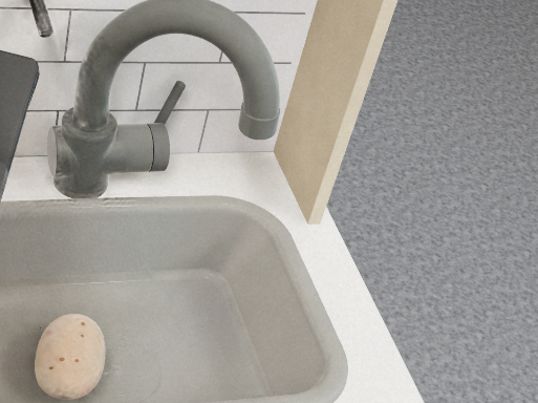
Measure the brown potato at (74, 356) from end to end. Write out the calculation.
Physical span: about 4.1 cm
Endpoints: (35, 353), (104, 359)
Span in the image = sqrt((104 - 35)^2 + (359 - 353)^2) = 69 px
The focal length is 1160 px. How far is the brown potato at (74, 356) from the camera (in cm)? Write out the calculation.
Depth = focal length * physical span / span in the image = 1160 * 4.1 / 69 = 68.9 cm
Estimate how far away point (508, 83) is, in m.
2.172
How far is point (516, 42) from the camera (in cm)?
228.7
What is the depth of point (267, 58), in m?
0.641
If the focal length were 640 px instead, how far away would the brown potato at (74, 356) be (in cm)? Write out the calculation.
Depth = focal length * physical span / span in the image = 640 * 4.1 / 69 = 38.0 cm
